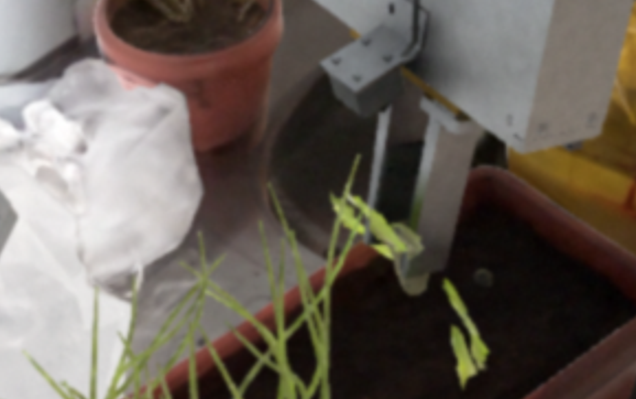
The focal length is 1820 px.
est. distance the round terracotta flower pot at (177, 3) to the spot at (410, 303) (meters): 0.304
the lettuce seedling at (397, 243) distance from lens (meters): 0.823
the round terracotta flower pot at (177, 3) vs the spot at (410, 303) nearer: spot at (410, 303)
